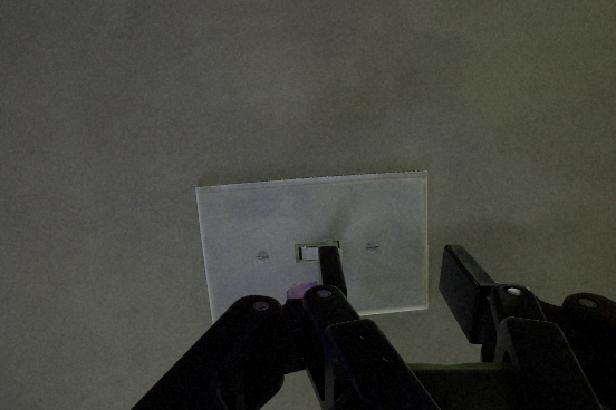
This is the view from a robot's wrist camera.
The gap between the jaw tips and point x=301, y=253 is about 6.8 cm.
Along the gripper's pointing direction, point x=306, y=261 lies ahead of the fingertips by 5.2 cm.
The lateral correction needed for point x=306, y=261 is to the left.
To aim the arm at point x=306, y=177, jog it 3.4 cm left and 2.4 cm up.
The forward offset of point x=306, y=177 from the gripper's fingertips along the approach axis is 6.1 cm.
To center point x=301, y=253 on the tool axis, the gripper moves 3.7 cm left and 1.8 cm down.
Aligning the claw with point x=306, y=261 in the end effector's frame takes 3.4 cm left and 2.1 cm down.
